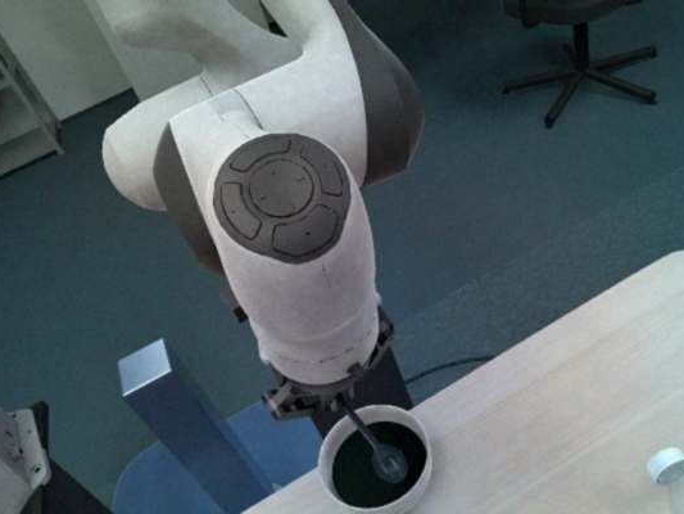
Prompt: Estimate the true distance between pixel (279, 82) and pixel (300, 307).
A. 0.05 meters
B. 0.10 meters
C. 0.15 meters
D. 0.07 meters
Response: C

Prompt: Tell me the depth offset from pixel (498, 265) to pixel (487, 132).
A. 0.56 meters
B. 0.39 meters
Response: A

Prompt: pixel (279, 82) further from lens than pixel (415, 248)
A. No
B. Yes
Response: A

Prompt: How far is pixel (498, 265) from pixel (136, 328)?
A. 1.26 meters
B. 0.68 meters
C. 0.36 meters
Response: A

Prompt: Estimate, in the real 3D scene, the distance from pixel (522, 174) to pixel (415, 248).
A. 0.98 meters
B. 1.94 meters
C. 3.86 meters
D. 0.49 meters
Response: D

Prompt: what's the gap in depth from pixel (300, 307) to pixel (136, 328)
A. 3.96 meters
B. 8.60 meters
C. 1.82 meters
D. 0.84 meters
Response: C

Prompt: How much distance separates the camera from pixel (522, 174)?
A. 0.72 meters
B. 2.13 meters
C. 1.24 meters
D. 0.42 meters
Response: B

